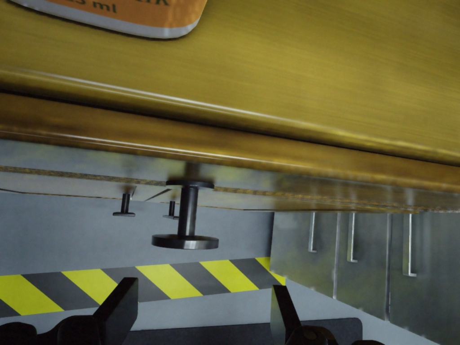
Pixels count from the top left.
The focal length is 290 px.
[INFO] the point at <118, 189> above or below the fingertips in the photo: Above
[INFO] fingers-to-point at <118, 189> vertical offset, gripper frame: Up: 1.4cm
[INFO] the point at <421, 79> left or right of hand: Right
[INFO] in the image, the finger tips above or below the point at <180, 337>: Above
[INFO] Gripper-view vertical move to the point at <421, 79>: Up
